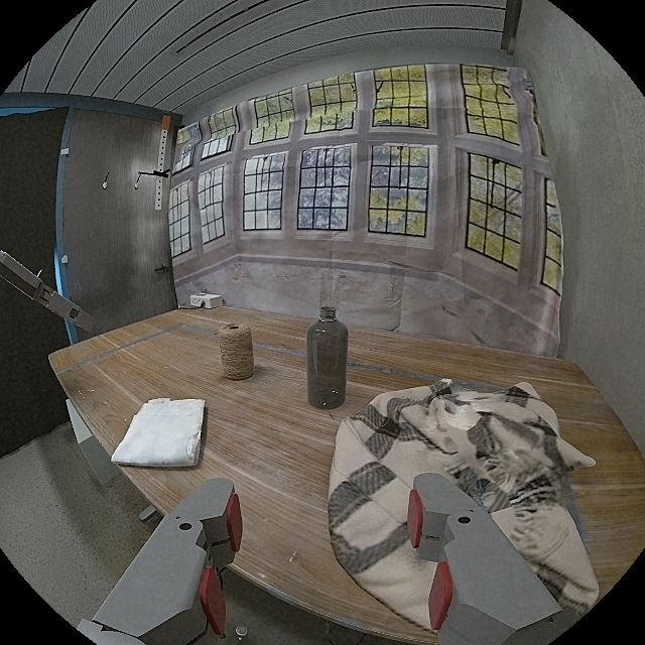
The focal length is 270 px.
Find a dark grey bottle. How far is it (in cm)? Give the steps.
Position in the image: (331, 381)
Edges: (327, 306), (327, 410)
Apparent span = 410 - 306 = 104 px
Real span ≈ 17.0 cm
Distance = focal length * real span / apparent span = 270 * 17.0 / 104 = 44.1 cm
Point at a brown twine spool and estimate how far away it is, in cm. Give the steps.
Position in the image: (241, 346)
Edges: (233, 323), (239, 380)
Apparent span = sqrt((239 - 233)^2 + (380 - 323)^2) = 57 px
Real span ≈ 11.7 cm
Distance = focal length * real span / apparent span = 270 * 11.7 / 57 = 55.4 cm
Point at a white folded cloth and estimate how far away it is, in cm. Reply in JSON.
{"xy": [156, 437], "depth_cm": 32.1}
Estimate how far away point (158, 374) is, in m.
0.525
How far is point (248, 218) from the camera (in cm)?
91.1
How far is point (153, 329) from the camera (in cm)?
81.3
